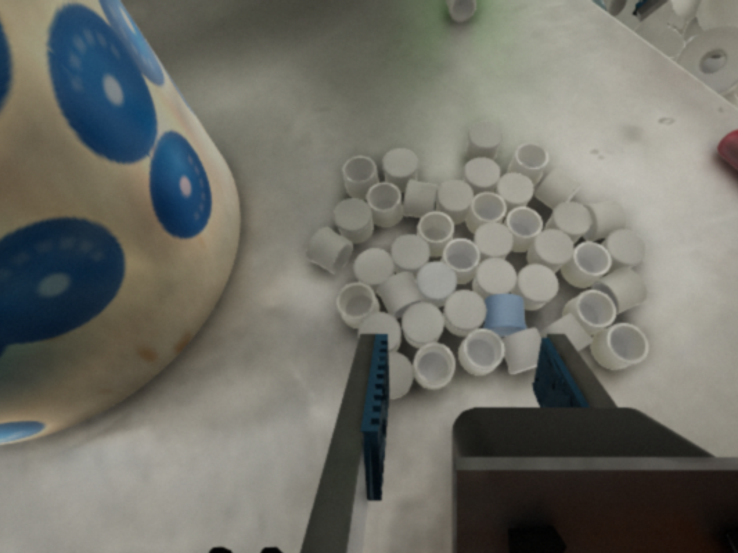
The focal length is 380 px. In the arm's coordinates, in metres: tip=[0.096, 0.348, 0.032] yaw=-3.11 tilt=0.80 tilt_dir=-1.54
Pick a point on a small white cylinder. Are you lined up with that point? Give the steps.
Small white cylinder: at (493, 269)
Where the gripper would land if lowered straight down: (448, 379)
Error right in the picture ~ 0.025 m
Error up in the picture ~ 0.054 m
Picture right, in the arm's axes = (cos(yaw), sin(yaw)) = (cos(-3.11), sin(-3.11)) = (-1.000, -0.032)
Picture up, in the arm's axes = (-sin(yaw), cos(yaw)) = (0.032, -1.000)
Move = error right * picture right + error up * picture up = 0.025 * (-1.000, -0.032) + 0.054 * (0.032, -1.000) = (-0.023, -0.055) m
Target = tip + move = (0.096, 0.348) + (-0.023, -0.055) = (0.073, 0.293) m
Distance to move = sqrt((-0.023)**2 + (-0.055)**2) = 0.060 m
Lined up (within 0.02 m)? 0.060 >= 0.02, so no
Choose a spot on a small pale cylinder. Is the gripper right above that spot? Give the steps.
Small pale cylinder: at (443, 283)
Where the gripper would land if lowered straight down: (448, 379)
Error right in the picture ~ -0.001 m
Error up in the picture ~ 0.047 m
Picture right, in the arm's axes = (cos(yaw), sin(yaw)) = (cos(-3.11), sin(-3.11)) = (-1.000, -0.032)
Picture up, in the arm's axes = (-sin(yaw), cos(yaw)) = (0.032, -1.000)
Move = error right * picture right + error up * picture up = -0.001 * (-1.000, -0.032) + 0.047 * (0.032, -1.000) = (0.003, -0.047) m
Target = tip + move = (0.096, 0.348) + (0.003, -0.047) = (0.099, 0.301) m
Distance to move = sqrt(0.003**2 + (-0.047)**2) = 0.047 m
Lined up (within 0.02 m)? 0.047 >= 0.02, so no
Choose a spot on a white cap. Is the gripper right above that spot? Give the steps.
White cap: at (712, 39)
Where the gripper would land if lowered straight down: (448, 379)
Error right in the picture ~ 0.254 m
Error up in the picture ~ 0.301 m
Picture right, in the arm's axes = (cos(yaw), sin(yaw)) = (cos(-3.11), sin(-3.11)) = (-1.000, -0.032)
Picture up, in the arm's axes = (-sin(yaw), cos(yaw)) = (0.032, -1.000)
Move = error right * picture right + error up * picture up = 0.254 * (-1.000, -0.032) + 0.301 * (0.032, -1.000) = (-0.244, -0.309) m
Target = tip + move = (0.096, 0.348) + (-0.244, -0.309) = (-0.148, 0.039) m
Distance to move = sqrt((-0.244)**2 + (-0.309)**2) = 0.394 m
Lined up (within 0.02 m)? 0.394 >= 0.02, so no
